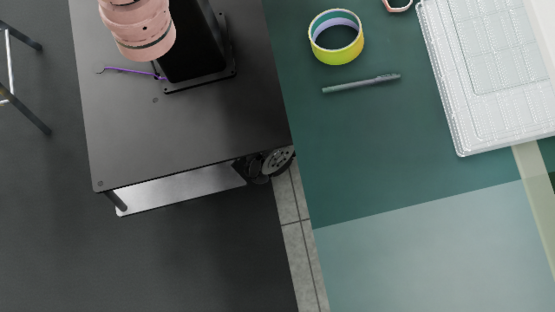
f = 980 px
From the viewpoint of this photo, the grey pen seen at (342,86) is 1.7m away.
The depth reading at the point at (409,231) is 1.6m.
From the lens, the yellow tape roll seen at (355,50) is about 1.7m away.
